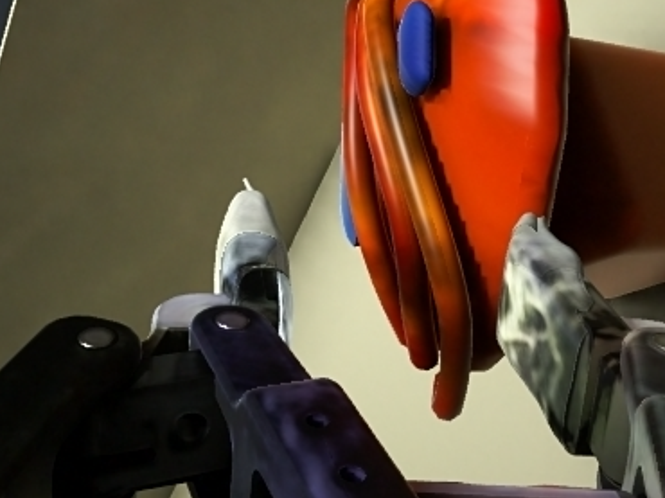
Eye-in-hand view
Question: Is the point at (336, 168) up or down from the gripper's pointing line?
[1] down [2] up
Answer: [1] down

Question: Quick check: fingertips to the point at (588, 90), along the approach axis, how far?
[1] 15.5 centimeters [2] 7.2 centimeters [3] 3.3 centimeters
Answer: [3] 3.3 centimeters

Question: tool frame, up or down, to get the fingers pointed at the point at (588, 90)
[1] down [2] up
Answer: [2] up

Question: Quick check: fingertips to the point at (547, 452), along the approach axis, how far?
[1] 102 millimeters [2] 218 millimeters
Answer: [1] 102 millimeters

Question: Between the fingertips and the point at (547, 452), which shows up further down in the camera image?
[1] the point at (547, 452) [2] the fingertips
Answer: [1] the point at (547, 452)

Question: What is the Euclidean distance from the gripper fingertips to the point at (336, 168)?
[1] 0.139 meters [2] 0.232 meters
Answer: [2] 0.232 meters

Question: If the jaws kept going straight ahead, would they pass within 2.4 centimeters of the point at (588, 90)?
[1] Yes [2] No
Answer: [2] No

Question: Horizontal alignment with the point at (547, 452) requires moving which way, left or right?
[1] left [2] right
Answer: [2] right

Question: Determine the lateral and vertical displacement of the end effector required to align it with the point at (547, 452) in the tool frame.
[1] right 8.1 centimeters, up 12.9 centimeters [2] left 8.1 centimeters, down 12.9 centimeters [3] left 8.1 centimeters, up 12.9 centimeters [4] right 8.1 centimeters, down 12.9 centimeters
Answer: [4] right 8.1 centimeters, down 12.9 centimeters

